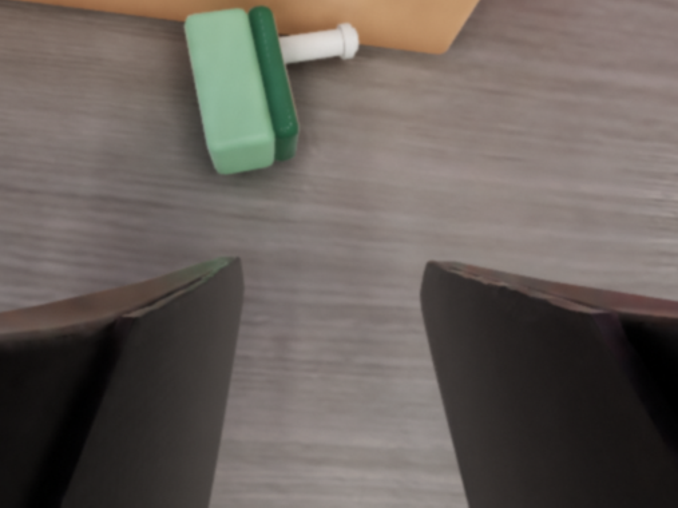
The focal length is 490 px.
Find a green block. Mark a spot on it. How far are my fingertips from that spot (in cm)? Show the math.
Where the fingertips would meet: at (340, 248), depth ≈ 10.0 cm
Green block: at (223, 64), depth ≈ 15.0 cm
Forward = object depth - fingertip depth = 15.0 - 10.0 = 5.0 cm
Right of the fingertips ≈ -3.4 cm
Down from the fingertips ≈ -5.4 cm
Distance = √(forward² + right² + down²) = √(5.0² + (-3.4)² + (-5.4)²) = 8.1 cm
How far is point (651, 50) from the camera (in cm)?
20.3
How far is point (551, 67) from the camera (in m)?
0.196
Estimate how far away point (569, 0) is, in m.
0.204
